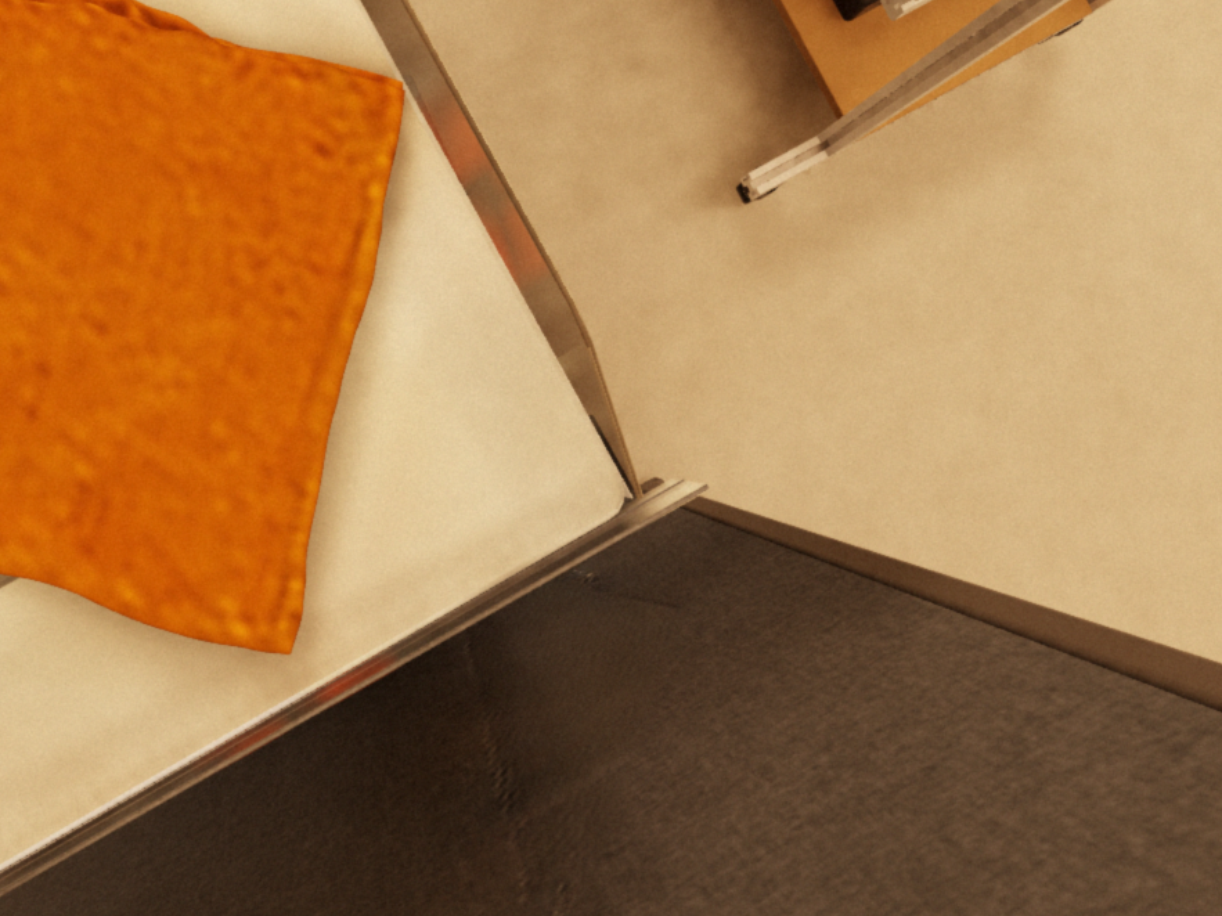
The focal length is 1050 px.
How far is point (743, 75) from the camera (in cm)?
91.6
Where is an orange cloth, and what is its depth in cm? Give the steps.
Location: (151, 439)
Endpoints: (12, 576), (153, 8)
Size in the image = sqrt((153 - 12)^2 + (576 - 8)^2) = 585 px
True size ≈ 11.0 cm
Distance = focal length * true size / size in the image = 1050 * 11.0 / 585 = 19.7 cm
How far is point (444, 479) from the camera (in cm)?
21.3
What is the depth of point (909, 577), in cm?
46.0
